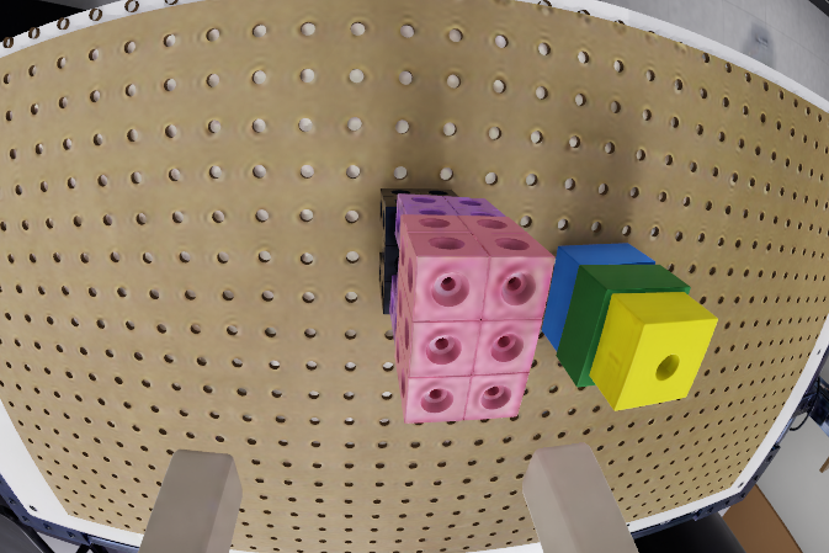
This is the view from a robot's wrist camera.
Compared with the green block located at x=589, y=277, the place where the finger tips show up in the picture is lower.
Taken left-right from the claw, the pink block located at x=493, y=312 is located 3 centimeters right.
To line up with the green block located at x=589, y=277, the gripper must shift right.
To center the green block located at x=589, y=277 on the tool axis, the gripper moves 11 centimeters right and 1 centimeter up.
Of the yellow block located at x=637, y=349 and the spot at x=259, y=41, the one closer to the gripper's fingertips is the yellow block located at x=637, y=349.
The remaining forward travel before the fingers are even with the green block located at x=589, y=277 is 11 centimeters.
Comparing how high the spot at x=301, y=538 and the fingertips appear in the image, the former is lower.
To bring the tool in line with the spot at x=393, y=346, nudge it right.
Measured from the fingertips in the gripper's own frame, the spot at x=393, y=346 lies 2 centimeters right, 6 centimeters down and 16 centimeters forward.
